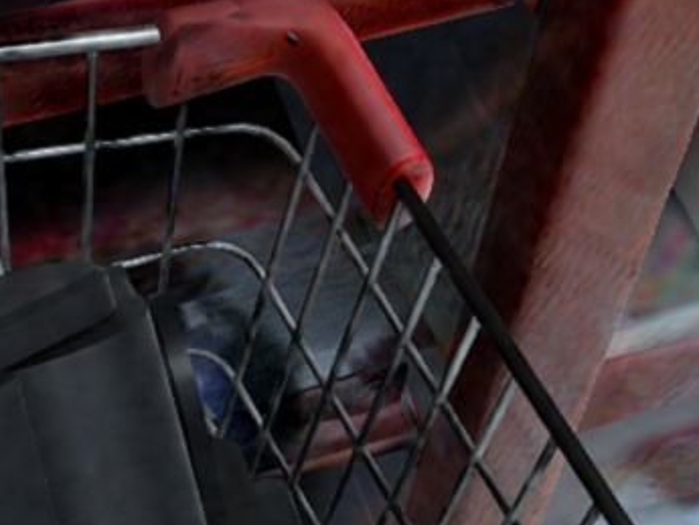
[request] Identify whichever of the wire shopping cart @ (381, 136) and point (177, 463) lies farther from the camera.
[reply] Probably the wire shopping cart @ (381, 136).
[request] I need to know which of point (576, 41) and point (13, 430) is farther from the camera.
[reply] Point (576, 41) is farther.
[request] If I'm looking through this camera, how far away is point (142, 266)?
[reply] It's roughly 96.3 cm from the lens.
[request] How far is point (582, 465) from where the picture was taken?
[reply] 59.1 cm or so.
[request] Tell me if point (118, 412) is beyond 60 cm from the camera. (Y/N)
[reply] N
